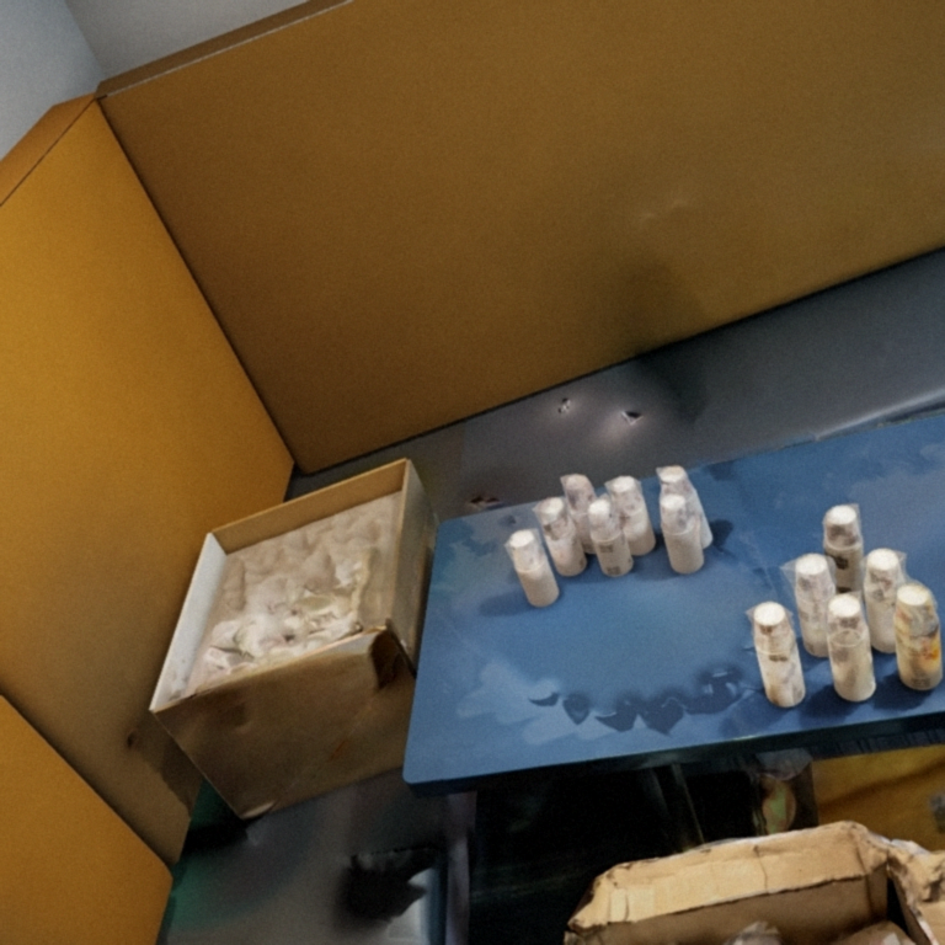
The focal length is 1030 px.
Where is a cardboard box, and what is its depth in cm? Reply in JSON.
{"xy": [318, 626], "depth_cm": 186.2}
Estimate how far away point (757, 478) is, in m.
1.86
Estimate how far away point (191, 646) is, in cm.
195.7
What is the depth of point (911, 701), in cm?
144.0
